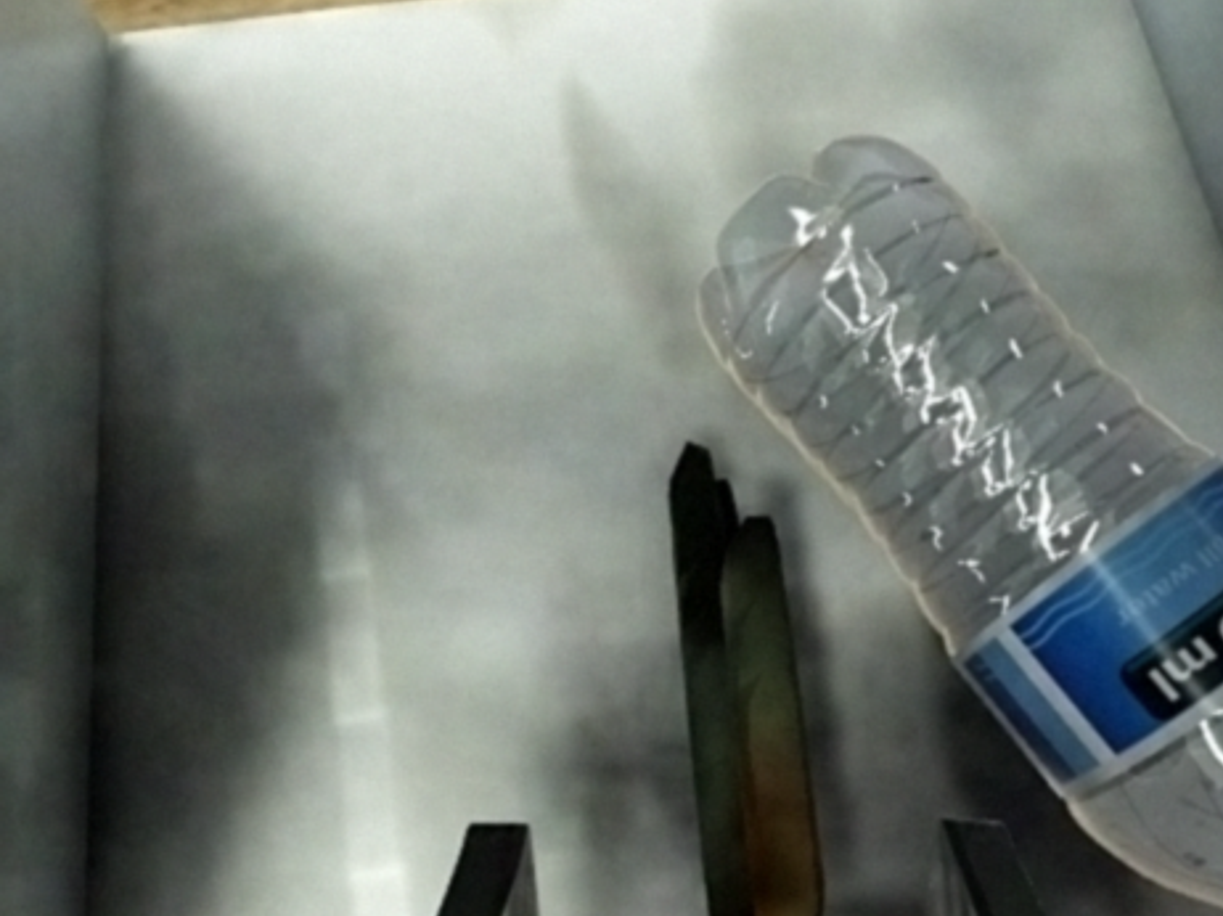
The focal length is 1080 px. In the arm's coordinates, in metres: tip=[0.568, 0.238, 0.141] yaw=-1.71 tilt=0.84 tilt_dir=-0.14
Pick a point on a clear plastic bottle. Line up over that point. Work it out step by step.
Clear plastic bottle: pixel (1015, 483)
Spot straight below the gripper: (711, 870)
Offset right in the image ≈ 0.055 m
Offset up in the image ≈ 0.066 m
Image right, in the arm's axes = (cos(yaw), sin(yaw)) = (cos(-1.71), sin(-1.71)) = (-0.139, -0.990)
Image up, in the arm's axes = (-sin(yaw), cos(yaw)) = (0.990, -0.139)
Move = offset right * image right + offset up * image up = 0.055 * (-0.139, -0.990) + 0.066 * (0.990, -0.139) = (0.058, -0.064) m
Goal = tip + move = (0.568, 0.238) + (0.058, -0.064) = (0.626, 0.174) m
Length of the move = sqrt(0.058^2 + (-0.064)^2) = 0.086 m
Lined up to begin with (within 0.02 m)? 0.086 >= 0.02, so no
